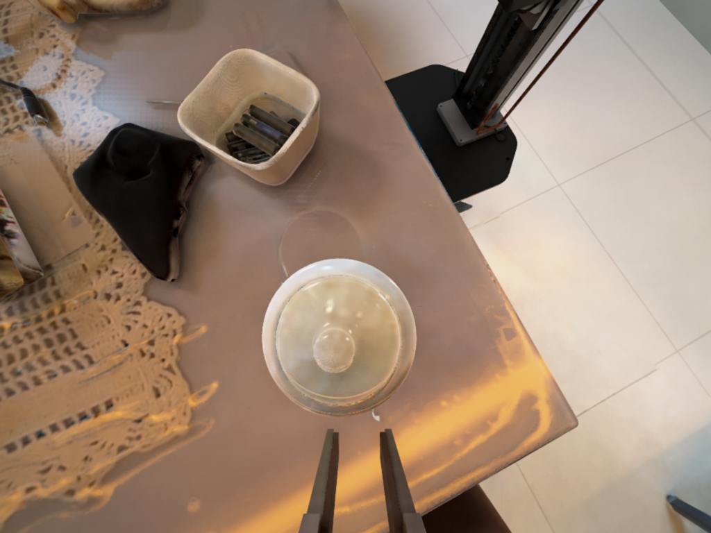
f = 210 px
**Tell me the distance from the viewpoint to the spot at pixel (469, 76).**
64 centimetres.

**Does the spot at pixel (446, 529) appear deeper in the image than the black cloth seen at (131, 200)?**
Yes.

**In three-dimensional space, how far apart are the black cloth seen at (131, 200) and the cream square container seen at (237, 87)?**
12 centimetres.

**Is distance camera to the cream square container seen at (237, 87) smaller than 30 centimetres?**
Yes.

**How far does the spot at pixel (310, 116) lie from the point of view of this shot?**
16 centimetres.

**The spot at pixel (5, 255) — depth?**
15 centimetres.

